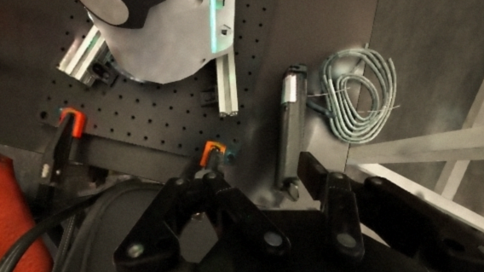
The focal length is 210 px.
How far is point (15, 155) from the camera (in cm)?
106.7
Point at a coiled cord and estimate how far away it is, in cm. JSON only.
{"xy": [381, 118], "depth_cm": 31.3}
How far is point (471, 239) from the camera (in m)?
0.078
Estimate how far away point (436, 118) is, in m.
1.077
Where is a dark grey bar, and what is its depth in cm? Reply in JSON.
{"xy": [293, 89], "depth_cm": 27.9}
